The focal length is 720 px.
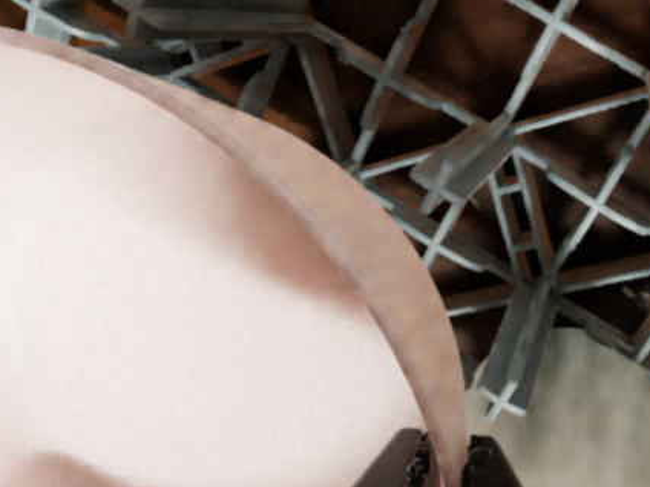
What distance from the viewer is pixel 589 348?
0.695 feet

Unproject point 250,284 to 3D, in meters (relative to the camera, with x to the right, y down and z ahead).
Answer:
(-0.012, 0.008, 0.132)

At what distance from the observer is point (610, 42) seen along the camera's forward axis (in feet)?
0.71

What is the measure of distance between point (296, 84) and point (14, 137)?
0.470 ft

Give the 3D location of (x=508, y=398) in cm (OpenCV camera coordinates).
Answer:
(4.3, 3.6, 15.9)

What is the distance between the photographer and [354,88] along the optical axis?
252 mm

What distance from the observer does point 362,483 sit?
7.5 centimetres

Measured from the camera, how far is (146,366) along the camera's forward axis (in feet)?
0.48

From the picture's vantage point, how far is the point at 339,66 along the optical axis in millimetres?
253

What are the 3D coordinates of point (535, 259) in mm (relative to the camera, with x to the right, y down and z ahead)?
(75, 6, 243)

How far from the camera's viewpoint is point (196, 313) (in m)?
0.14

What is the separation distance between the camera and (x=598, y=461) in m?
0.17

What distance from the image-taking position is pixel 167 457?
15.0 cm
